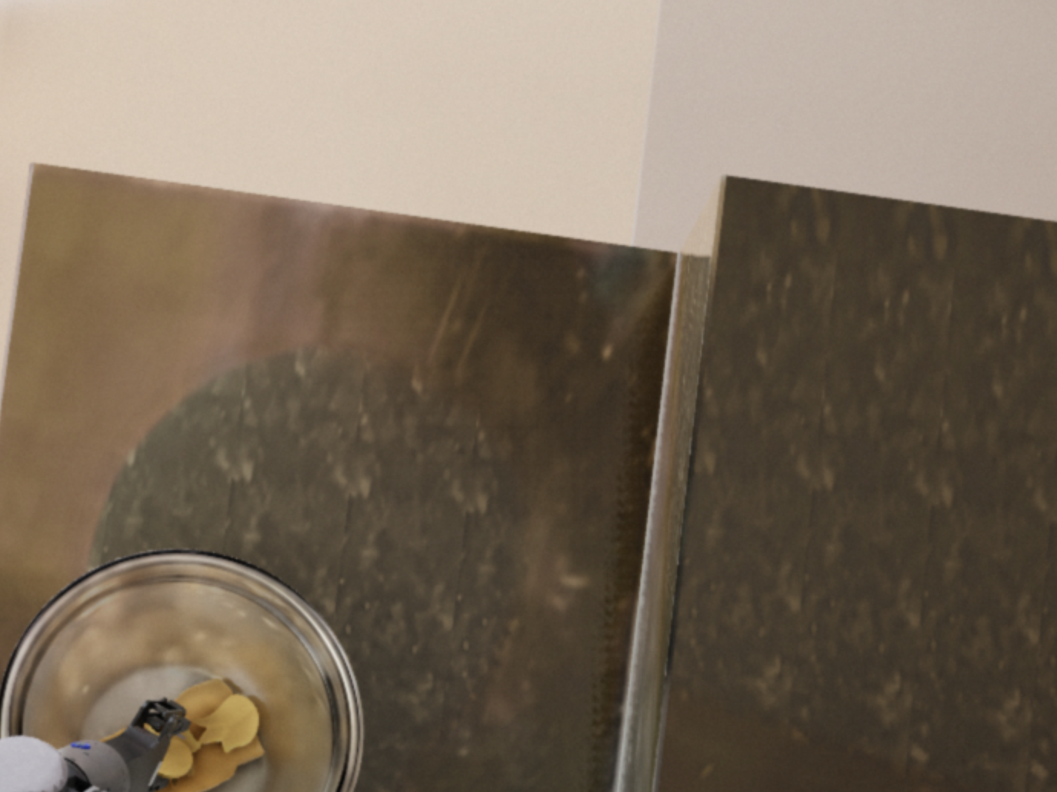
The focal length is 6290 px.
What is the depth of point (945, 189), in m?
5.59
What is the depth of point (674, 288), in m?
4.64
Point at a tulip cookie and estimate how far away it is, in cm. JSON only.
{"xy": [241, 720], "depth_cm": 452.0}
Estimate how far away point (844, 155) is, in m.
5.59
